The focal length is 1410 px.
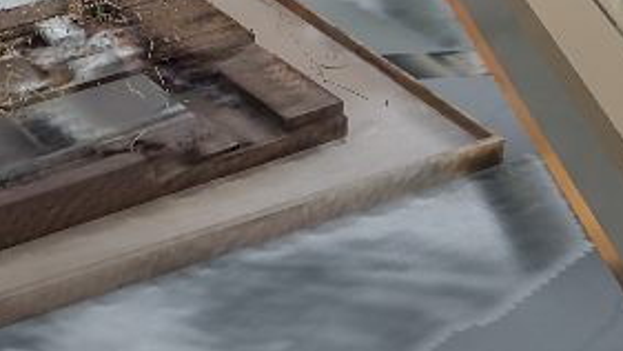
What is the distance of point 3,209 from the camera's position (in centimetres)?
98.8

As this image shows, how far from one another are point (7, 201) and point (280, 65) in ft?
1.000

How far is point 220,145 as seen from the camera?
3.605ft

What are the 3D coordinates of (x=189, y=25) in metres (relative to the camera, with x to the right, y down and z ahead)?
(-0.108, -0.133, 1.245)

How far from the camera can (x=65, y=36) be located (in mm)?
1202

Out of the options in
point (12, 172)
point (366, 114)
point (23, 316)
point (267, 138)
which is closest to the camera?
point (23, 316)

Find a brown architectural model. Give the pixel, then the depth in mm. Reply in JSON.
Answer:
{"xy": [9, 125], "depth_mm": 1091}

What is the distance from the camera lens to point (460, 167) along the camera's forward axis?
113.0 cm

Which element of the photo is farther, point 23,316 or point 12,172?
point 12,172

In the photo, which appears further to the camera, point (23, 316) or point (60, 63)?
point (60, 63)

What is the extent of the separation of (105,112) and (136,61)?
0.086m

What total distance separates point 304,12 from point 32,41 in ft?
0.899

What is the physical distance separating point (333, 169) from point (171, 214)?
14.1 centimetres

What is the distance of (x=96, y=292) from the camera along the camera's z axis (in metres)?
0.978

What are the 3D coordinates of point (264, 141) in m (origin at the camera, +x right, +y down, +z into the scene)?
(-0.037, -0.027, 1.116)

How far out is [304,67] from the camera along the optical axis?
126.4 cm

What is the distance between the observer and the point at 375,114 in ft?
3.924

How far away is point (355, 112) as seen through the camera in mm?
1198
